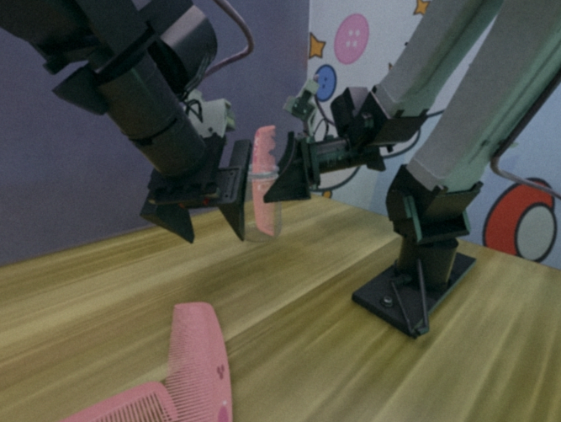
How much farther than the spot at x=48, y=24 is the pink comb at x=221, y=396 from the camera? 59 mm
Which would the camera see as farther away: the spot at x=152, y=178 or the spot at x=526, y=72? the spot at x=152, y=178
Depth reading at the spot at x=557, y=48? 192 mm
For the spot at x=277, y=359 and the spot at x=291, y=142, which is farther from the camera? the spot at x=291, y=142
I want to know how far the spot at x=377, y=390 is from the camera. 218 mm
Distance of the spot at x=377, y=390 relative to the pink comb at x=221, y=396? 134 mm
